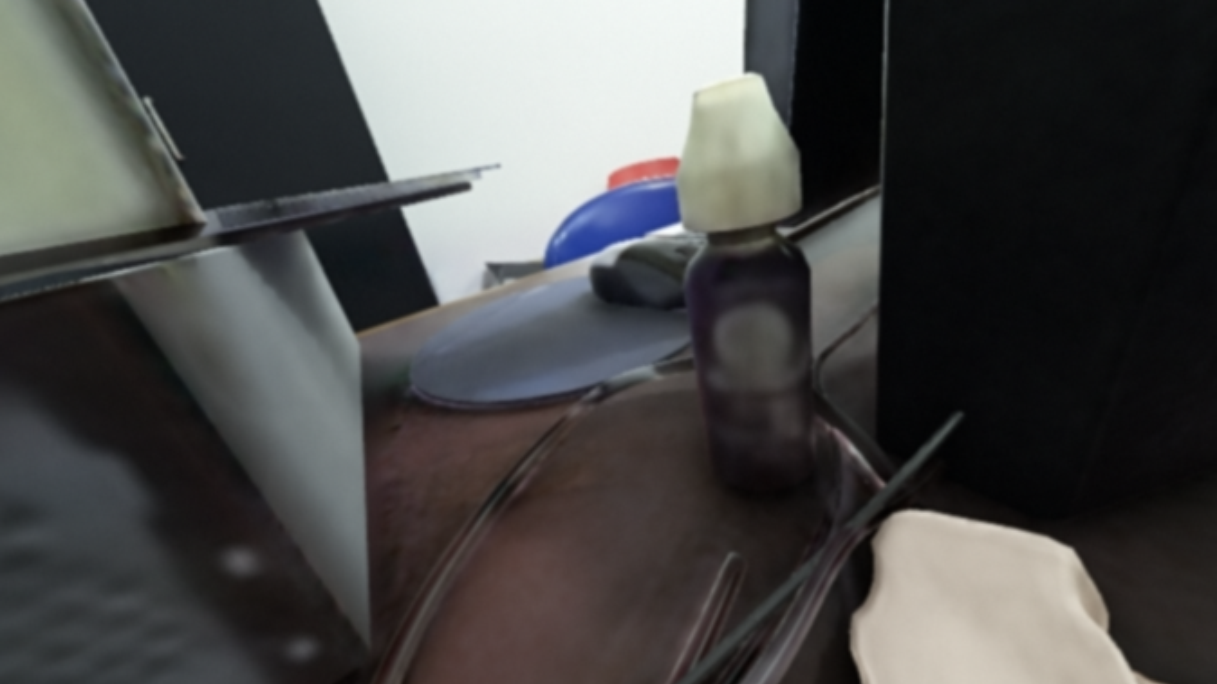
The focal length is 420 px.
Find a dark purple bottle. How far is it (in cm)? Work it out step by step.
Location: (775, 446)
Edges: (695, 366), (812, 350)
Apparent size = sqrt((812 - 695)^2 + (366 - 350)^2) = 118 px
Actual size: about 3.3 cm
Depth = focal length * actual size / apparent size = 420 * 3.3 / 118 = 11.7 cm
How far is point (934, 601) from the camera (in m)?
0.077
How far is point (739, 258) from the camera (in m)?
0.107
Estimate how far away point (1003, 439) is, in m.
0.105
